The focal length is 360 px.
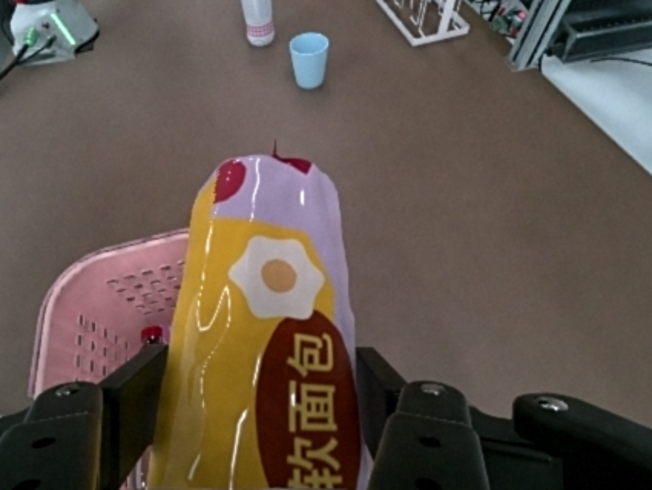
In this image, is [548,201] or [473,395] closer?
[473,395]

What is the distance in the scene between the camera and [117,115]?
0.72 meters

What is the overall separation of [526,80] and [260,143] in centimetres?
54.5

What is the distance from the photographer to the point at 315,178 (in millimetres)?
130

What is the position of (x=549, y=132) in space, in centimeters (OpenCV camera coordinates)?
(37.7, -20.1, 70.1)

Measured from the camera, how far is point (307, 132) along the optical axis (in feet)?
2.28

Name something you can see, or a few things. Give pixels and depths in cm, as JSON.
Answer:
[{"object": "black power supply", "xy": [617, 28], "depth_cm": 78.0}]

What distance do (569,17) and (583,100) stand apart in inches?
7.52

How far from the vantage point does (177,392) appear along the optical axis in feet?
0.29

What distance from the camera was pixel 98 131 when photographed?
693 mm

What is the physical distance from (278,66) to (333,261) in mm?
816

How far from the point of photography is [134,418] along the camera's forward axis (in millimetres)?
81

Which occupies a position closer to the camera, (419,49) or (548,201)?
(548,201)

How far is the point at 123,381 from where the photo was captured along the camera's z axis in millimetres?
77

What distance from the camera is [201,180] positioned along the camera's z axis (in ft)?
2.06

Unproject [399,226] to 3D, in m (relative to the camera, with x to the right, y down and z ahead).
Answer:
(0.101, -0.031, 0.589)

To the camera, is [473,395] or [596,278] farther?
[596,278]

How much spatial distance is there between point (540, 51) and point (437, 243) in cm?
48.9
